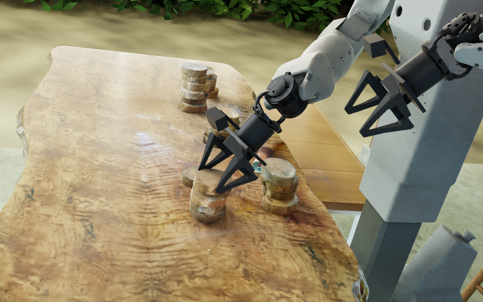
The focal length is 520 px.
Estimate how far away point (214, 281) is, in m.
0.849
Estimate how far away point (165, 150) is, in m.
1.223
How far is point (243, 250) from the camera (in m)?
0.935
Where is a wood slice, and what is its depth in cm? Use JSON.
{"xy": [284, 174], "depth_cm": 105.0}
